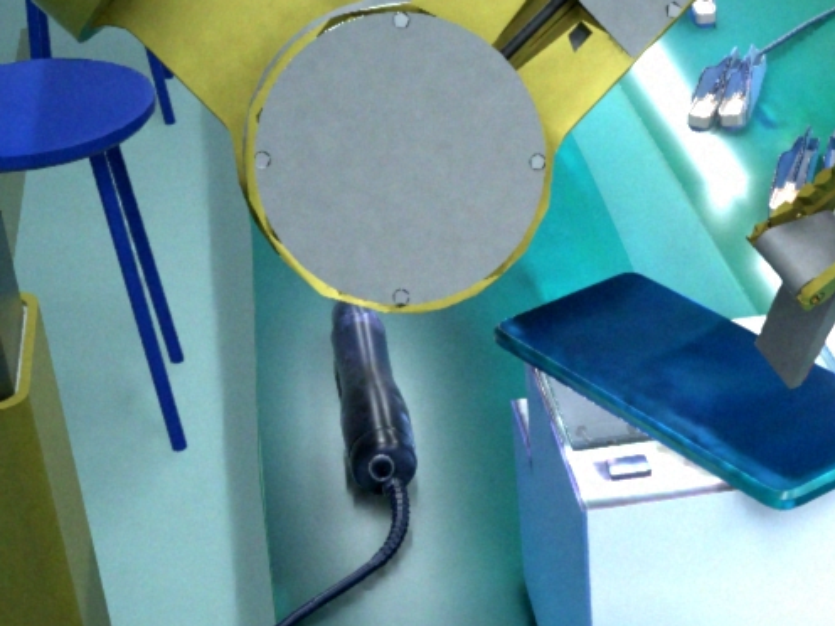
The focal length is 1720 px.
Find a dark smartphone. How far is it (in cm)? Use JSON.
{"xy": [761, 446], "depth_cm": 65.5}
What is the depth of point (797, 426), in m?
0.666
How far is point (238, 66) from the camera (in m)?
0.459
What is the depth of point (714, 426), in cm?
66.8
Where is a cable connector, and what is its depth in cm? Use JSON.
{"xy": [736, 79], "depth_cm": 139.4}
